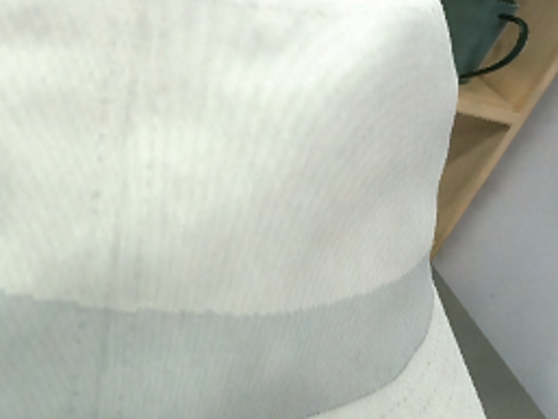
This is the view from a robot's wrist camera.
<question>Estimate the distance between the camera and the dark green mug @ (472,1).</question>
<answer>Approx. 0.616 meters.</answer>
<question>Which is at less depth: the surface at (550,53) or the surface at (344,222)?</question>
<answer>The surface at (344,222).</answer>
<question>What's the camera's distance to the surface at (318,270)?</question>
<answer>Approx. 0.108 meters.</answer>
<question>What's the distance to the surface at (24,300) from the camera position?</question>
<answer>Approx. 0.091 meters.</answer>
